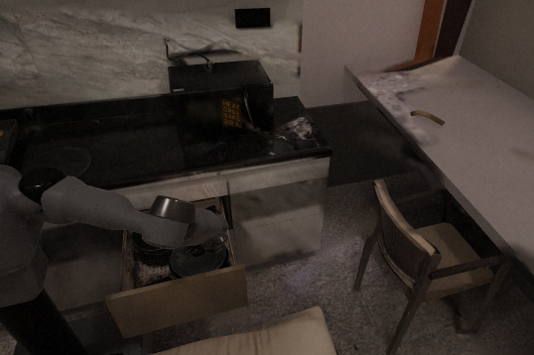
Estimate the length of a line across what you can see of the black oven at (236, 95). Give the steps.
Physical size ≈ 43.4 cm
Edge pixels: (172, 104), (273, 90)
Apparent size = √((273 - 172)² + (104 - 90)²) = 102 px
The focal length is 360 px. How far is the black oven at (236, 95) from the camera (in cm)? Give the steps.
Depth = focal length · physical size / apparent size = 360 · 43.4 / 102 = 153.2 cm
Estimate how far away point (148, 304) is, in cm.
128.3
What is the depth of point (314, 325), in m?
1.182
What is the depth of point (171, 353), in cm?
109.2
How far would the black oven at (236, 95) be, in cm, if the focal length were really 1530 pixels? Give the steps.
Depth = focal length · physical size / apparent size = 1530 · 43.4 / 102 = 651.0 cm
